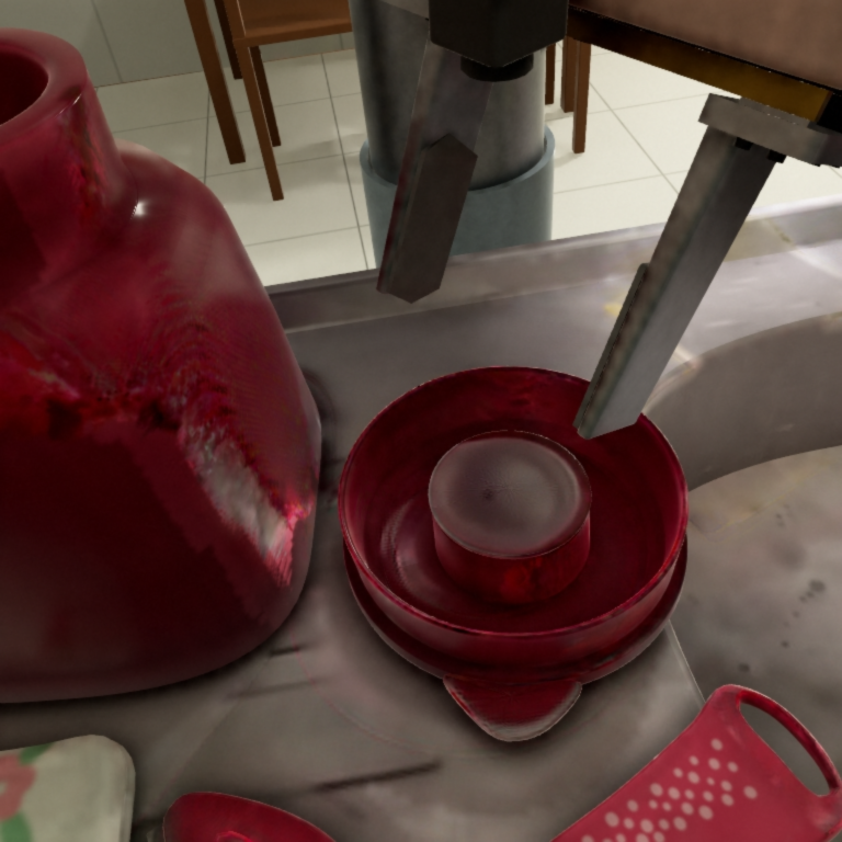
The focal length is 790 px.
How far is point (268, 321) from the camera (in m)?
0.313
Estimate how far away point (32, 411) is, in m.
0.203
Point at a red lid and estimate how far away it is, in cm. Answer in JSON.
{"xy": [489, 566], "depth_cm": 28.1}
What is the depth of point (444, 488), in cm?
29.6
